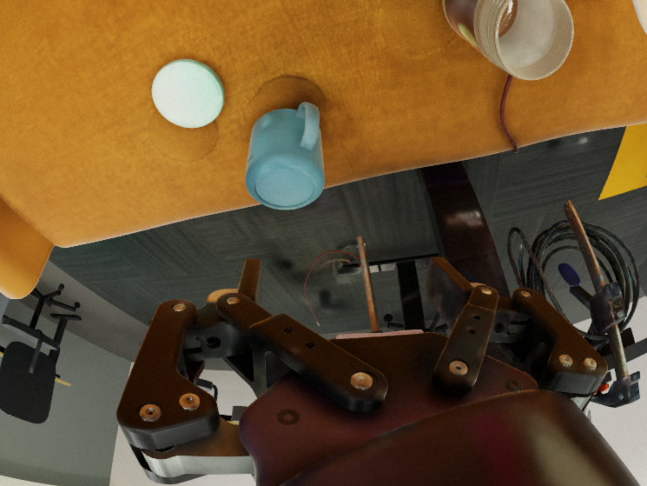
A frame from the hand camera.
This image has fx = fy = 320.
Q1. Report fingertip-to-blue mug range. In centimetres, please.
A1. Around 17.1cm.

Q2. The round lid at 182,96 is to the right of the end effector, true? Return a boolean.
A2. False

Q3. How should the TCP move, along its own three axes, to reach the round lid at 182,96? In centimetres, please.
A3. Left by 14.6cm, up by 10.9cm and forward by 19.6cm.

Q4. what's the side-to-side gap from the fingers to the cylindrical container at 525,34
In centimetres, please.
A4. Right by 19.4cm.

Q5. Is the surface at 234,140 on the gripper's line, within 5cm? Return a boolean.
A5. False

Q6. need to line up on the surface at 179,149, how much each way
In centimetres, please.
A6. Left by 16.8cm and up by 4.6cm.

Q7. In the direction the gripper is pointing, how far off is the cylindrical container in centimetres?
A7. Around 9.2cm.

